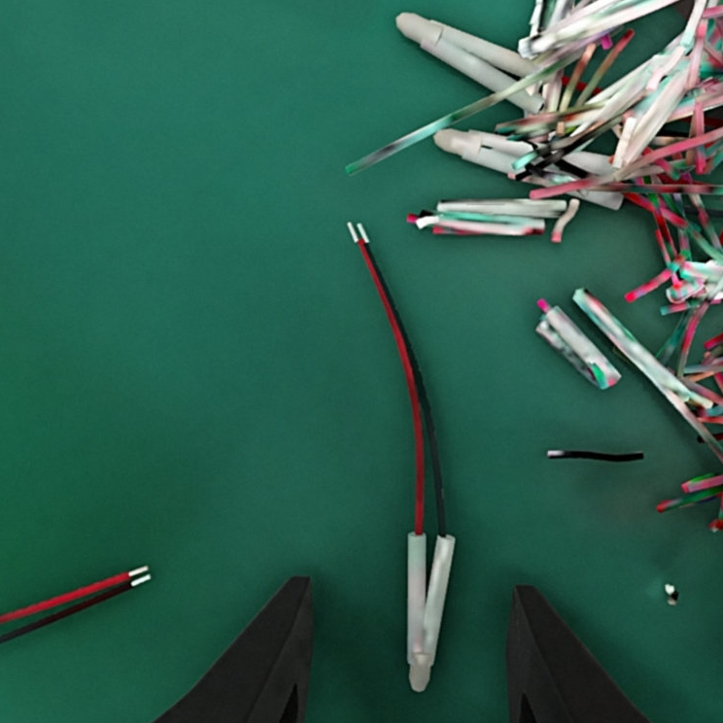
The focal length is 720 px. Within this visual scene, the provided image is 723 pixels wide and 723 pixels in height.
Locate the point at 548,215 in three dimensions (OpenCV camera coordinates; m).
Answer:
(0.028, -0.022, 0.106)

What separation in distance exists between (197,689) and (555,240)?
75 mm

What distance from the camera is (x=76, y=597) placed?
0.380 feet

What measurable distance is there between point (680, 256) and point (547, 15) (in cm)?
4.0

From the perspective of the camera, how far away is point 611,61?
100 mm

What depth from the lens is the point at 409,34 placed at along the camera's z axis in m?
0.11

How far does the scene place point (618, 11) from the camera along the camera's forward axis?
0.317 feet

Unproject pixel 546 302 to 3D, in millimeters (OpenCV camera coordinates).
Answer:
(28, -9, 106)

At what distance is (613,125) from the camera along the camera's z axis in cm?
10.0

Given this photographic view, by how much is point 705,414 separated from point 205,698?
78mm

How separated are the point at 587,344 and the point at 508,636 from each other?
1.80 inches

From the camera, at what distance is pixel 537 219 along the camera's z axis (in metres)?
0.11

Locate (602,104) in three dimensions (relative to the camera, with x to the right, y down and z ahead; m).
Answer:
(0.034, -0.037, 0.102)

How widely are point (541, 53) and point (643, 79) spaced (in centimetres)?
1.5

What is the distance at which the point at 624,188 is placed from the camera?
0.10 metres

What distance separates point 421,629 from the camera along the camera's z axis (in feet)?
0.36

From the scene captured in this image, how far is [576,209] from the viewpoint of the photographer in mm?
105

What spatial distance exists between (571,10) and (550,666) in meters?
0.09
